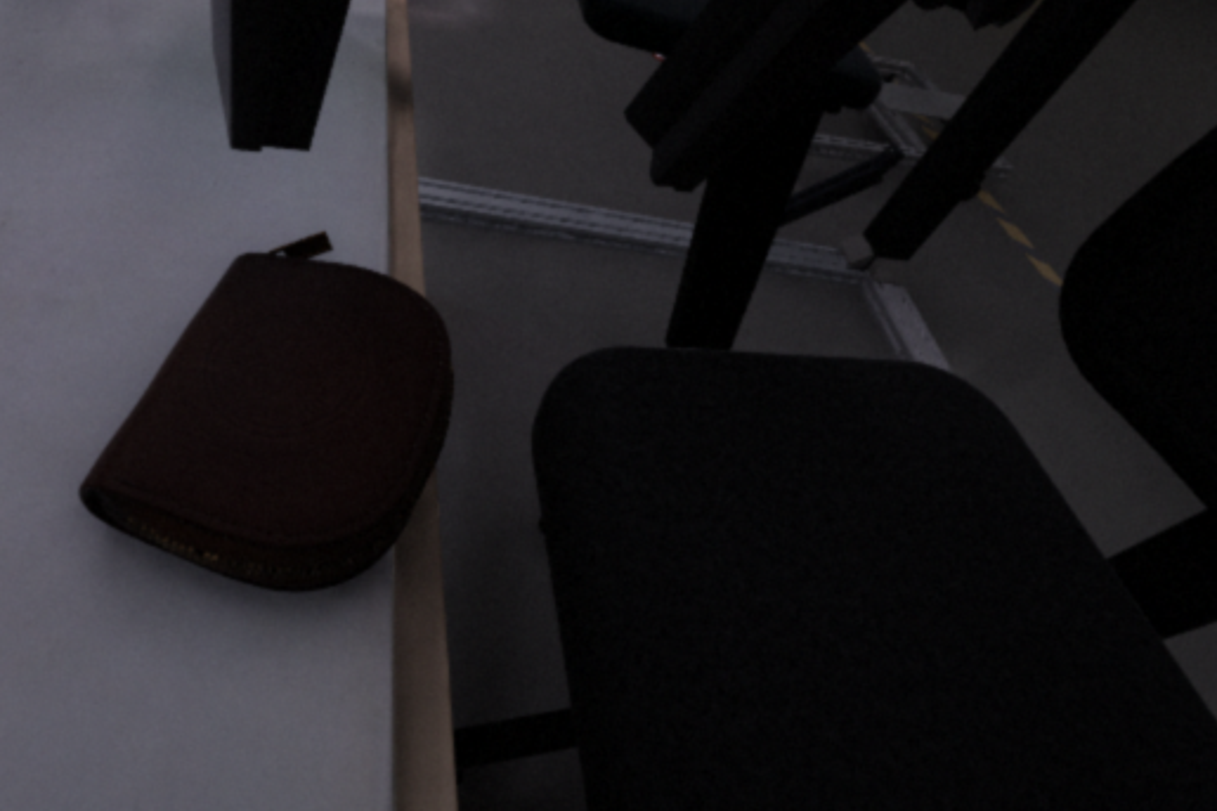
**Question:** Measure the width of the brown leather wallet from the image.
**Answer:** 0.087 meters

